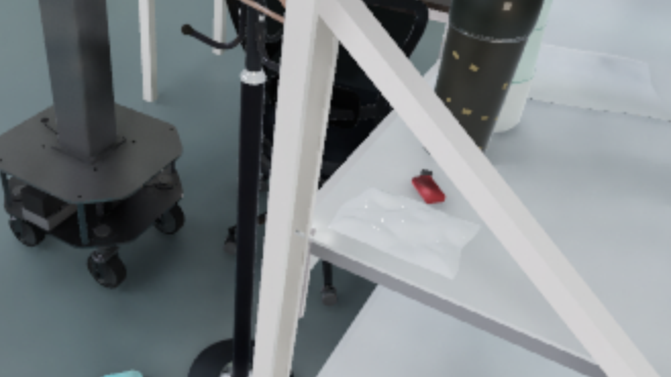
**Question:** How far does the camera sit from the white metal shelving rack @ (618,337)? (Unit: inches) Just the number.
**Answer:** 20.2

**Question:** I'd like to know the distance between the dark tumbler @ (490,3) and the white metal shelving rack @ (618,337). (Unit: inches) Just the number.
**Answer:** 12.3

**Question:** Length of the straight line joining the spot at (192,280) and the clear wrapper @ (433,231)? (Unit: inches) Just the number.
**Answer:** 65.1

